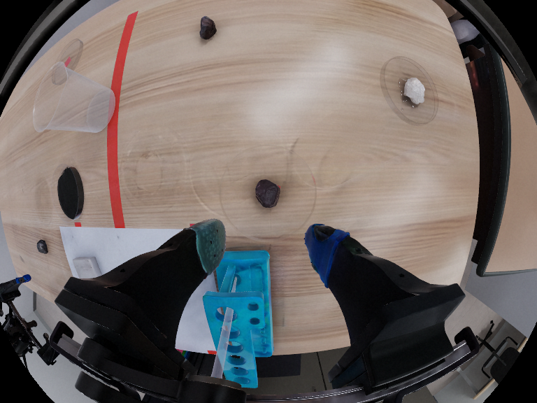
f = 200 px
Forward gap along the gripper's axis between gripper tips and the clear plastic beaker at <74, 103>, in m? Answer in JSON.
Answer: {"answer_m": 0.051}
Out of the clear petri dish at <289, 169> and the petri dish at <63, 194>, which is closer to the end effector? Answer in JSON.
Answer: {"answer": "clear petri dish"}
Measure the gap from the fingertips to the dark mineral at <211, 31>. Report lengths in m. Answer in JSON.
Answer: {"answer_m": 0.218}
Where's the spot at <298, 145> relative to you, gripper frame, all three ways, in m? Answer in JSON. Positive means right and down and forward.
Answer: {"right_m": 0.033, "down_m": -0.027, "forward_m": 0.101}
How much more forward travel do the fingers need to be level with the brown mineral at <263, 196>, in m? Answer in JSON.
Answer: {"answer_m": 0.065}
